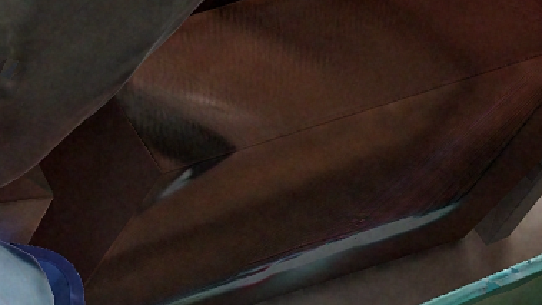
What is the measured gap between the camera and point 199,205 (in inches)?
149.35

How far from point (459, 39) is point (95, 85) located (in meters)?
0.559

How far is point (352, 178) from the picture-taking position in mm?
3957

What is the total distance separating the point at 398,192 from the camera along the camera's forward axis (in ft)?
13.456

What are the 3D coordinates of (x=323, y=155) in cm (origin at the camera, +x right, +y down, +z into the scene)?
(6.7, 0.4, 384.3)

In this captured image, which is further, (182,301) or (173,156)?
(182,301)

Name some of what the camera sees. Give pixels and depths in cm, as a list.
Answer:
- large grey sack [29,27]: 345.4 cm

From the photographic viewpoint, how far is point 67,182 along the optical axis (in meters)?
3.852

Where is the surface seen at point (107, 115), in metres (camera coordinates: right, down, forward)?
(-0.202, -0.046, 3.751)

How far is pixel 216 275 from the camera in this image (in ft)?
13.243

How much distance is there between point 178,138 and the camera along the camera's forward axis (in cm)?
369.7

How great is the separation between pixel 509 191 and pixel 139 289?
2.222ft

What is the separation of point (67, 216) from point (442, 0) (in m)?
0.558

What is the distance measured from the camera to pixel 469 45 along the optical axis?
12.727ft

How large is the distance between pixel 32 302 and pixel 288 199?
1.490 feet

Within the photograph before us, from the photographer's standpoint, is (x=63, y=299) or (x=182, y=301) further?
(x=182, y=301)

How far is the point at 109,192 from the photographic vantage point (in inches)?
148.24
